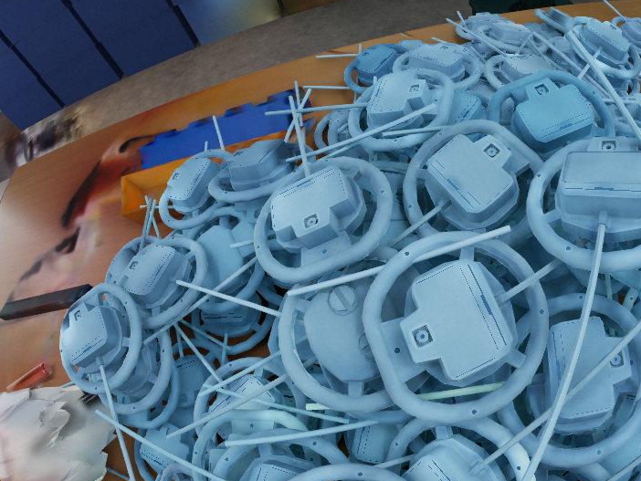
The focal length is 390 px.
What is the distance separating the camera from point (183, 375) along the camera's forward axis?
367 mm

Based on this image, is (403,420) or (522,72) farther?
(522,72)

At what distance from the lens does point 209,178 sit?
0.39 m

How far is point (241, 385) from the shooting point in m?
0.31

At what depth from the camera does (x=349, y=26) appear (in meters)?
1.96

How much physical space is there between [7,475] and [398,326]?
0.51 m

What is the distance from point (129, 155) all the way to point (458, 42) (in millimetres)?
606

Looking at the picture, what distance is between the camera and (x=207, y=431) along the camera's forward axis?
0.901 feet

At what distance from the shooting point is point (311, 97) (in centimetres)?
56.8

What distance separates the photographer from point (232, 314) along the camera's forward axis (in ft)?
1.28

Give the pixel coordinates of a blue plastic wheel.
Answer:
[487, 171]

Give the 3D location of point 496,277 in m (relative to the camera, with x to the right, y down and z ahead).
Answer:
(0.137, 0.030, 0.281)

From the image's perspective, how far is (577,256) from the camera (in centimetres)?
16.7

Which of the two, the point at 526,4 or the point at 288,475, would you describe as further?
the point at 526,4

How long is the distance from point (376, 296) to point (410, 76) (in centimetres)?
20.6

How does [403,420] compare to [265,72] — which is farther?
[265,72]

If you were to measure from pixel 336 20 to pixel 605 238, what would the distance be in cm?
226.2

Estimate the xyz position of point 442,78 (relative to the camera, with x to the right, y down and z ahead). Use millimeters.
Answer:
(112, -140, 314)
